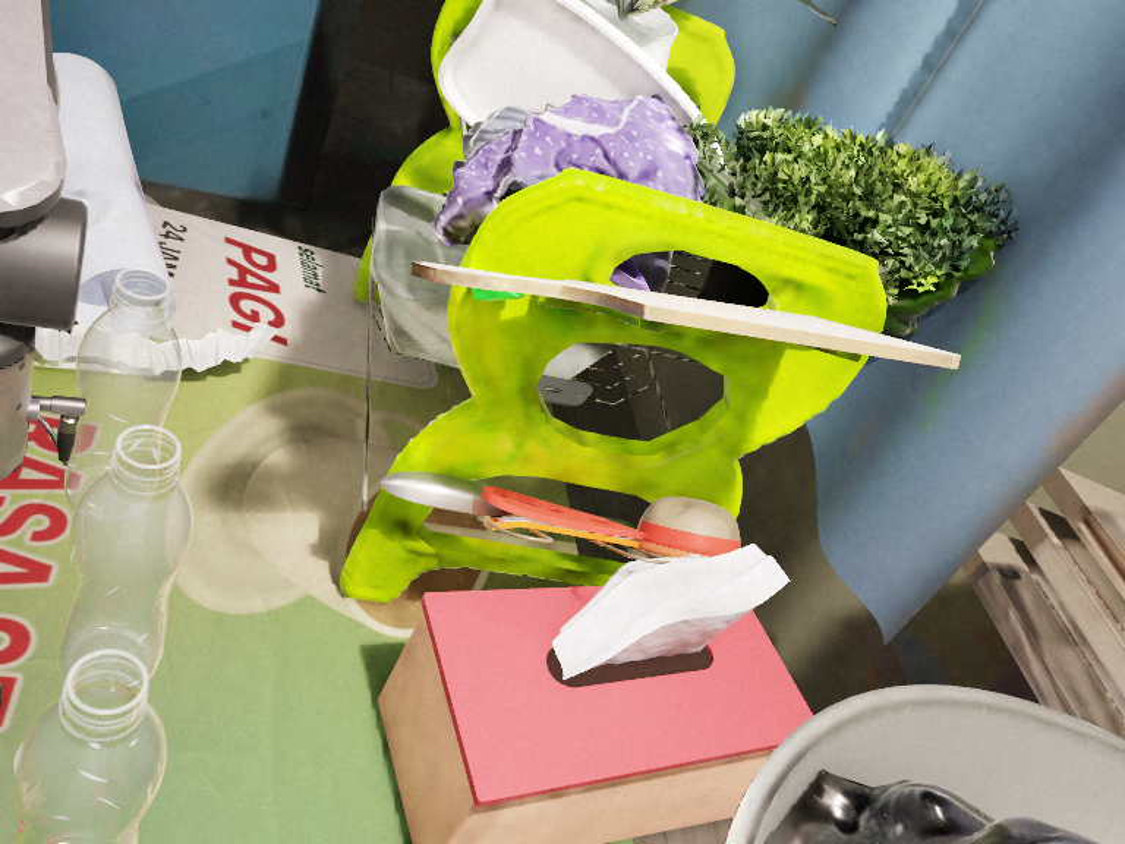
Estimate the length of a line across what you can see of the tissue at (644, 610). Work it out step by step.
Actual span: about 15.1 cm
Opposite edges: (561, 628), (789, 580)
Apparent span = sqrt((789 - 561)^2 + (628 - 580)^2) = 233 px
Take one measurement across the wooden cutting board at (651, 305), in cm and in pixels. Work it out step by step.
Actual span: about 29.2 cm
Opposite edges: (411, 267), (960, 355)
Apparent span = sqrt((960 - 411)^2 + (355 - 267)^2) = 556 px
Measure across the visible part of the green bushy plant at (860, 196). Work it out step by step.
Actual span: about 21.1 cm
Opposite edges: (743, 113), (974, 278)
Apparent span = sqrt((974 - 743)^2 + (278 - 113)^2) = 284 px
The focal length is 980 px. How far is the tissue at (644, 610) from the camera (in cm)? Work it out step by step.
Depth = focal length * actual span / apparent span = 980 * 15.1 / 233 = 63.5 cm
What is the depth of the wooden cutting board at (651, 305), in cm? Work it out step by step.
Depth = focal length * actual span / apparent span = 980 * 29.2 / 556 = 51.5 cm
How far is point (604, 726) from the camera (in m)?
0.63
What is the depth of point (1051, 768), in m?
0.42
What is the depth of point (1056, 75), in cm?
65.3
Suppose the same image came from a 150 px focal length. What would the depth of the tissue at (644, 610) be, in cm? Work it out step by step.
Depth = focal length * actual span / apparent span = 150 * 15.1 / 233 = 9.7 cm
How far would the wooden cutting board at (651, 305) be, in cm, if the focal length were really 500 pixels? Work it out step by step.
Depth = focal length * actual span / apparent span = 500 * 29.2 / 556 = 26.3 cm
